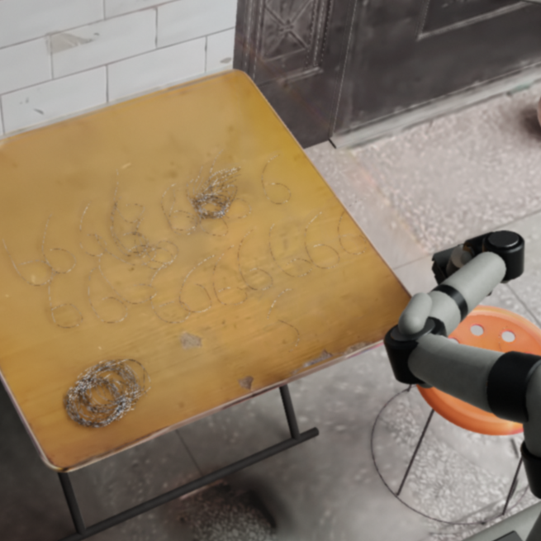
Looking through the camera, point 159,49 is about 8ft away.
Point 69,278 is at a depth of 7ft.
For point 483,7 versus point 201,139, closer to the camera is point 201,139.
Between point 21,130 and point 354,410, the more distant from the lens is point 354,410.
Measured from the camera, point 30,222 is 7ft away.
